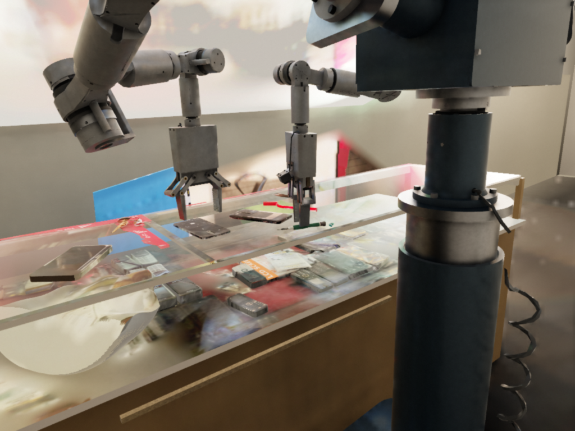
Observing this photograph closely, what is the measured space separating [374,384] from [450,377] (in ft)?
2.07

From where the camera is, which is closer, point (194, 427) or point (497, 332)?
point (194, 427)

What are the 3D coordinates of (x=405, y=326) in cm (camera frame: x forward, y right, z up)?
(65.4, 18.7, -17.6)

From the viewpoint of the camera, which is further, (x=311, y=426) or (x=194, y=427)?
(x=311, y=426)

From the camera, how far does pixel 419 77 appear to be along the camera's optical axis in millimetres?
483

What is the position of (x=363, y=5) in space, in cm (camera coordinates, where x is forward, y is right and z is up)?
(39.7, 7.3, 20.1)

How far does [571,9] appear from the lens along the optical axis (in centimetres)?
65.0

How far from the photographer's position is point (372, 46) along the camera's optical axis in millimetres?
524

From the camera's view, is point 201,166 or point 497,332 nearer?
point 201,166

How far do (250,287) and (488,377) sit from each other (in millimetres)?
581

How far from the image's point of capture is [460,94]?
1.743 feet

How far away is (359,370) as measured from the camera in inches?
45.30

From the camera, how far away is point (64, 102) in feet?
1.90

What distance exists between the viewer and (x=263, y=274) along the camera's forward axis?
1105 mm

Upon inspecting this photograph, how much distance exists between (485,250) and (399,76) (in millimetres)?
275

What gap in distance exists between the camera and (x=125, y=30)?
1.365 ft

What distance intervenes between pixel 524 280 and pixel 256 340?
206.1 cm

